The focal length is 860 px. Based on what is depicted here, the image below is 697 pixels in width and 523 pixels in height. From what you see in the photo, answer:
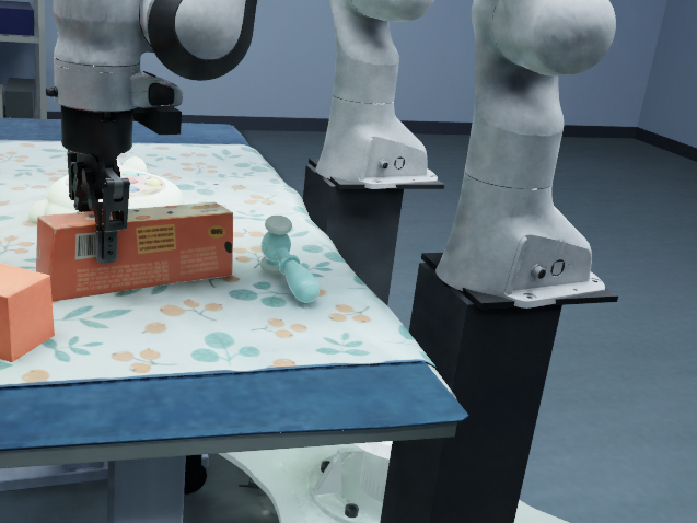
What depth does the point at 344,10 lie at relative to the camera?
146.9cm

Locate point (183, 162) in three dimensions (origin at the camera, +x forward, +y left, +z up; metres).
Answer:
(1.527, 0.296, 0.177)

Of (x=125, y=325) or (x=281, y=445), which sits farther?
(x=125, y=325)

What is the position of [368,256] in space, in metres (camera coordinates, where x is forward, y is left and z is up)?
(1.569, -0.036, 0.009)

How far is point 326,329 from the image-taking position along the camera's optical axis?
942mm

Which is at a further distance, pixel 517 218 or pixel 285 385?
pixel 517 218

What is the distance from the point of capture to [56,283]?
0.926m

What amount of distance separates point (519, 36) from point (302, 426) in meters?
0.493

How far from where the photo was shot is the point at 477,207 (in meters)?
1.069

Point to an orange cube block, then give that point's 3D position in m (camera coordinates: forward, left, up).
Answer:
(1, 310), at (0.781, 0.321, -0.045)

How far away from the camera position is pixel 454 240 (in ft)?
3.632

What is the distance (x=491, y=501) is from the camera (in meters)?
1.203

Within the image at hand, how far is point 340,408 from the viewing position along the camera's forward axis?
794 millimetres

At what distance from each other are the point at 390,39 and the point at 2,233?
749 millimetres

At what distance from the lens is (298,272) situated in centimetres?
100.3

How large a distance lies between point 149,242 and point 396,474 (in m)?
0.539

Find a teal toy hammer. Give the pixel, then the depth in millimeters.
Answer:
(308, 293), 987 millimeters

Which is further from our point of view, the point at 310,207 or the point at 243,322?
the point at 310,207

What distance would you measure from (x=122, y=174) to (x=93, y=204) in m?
0.351
